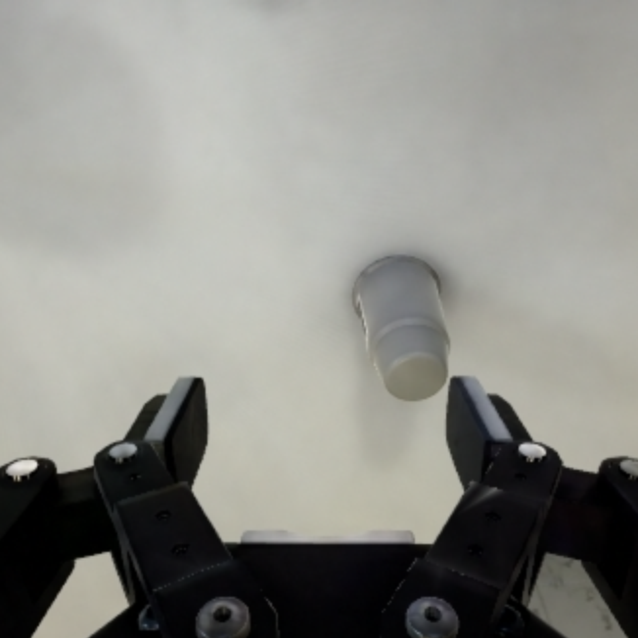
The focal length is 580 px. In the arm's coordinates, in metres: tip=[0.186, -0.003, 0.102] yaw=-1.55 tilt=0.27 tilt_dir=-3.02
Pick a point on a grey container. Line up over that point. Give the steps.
Grey container: pixel (388, 312)
Spot straight below the gripper: (317, 206)
Offset right in the picture ≈ 0.030 m
Offset up in the picture ≈ -0.033 m
Picture right, in the arm's axes = (cos(yaw), sin(yaw)) = (cos(-1.55), sin(-1.55)) = (0.021, -1.000)
Picture up, in the arm's axes = (-sin(yaw), cos(yaw)) = (1.000, 0.021)
Move = offset right × picture right + offset up × picture up = 0.030 × (0.021, -1.000) + (-0.033) × (1.000, 0.021) = (-0.032, -0.031) m
New position = tip + move = (0.186, -0.003) + (-0.032, -0.031) = (0.154, -0.034) m
Distance to move = √((-0.032)² + (-0.031)²) = 0.045 m
Lined up before the move (within 0.02 m)? 0.045 ≥ 0.02, so no
